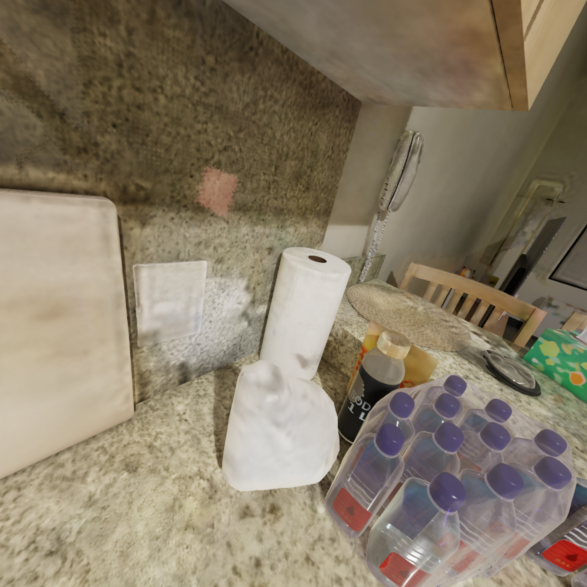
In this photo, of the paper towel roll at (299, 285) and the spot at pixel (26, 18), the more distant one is the paper towel roll at (299, 285).
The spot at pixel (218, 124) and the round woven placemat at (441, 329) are 738 mm apart.
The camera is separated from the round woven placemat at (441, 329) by 745 mm.
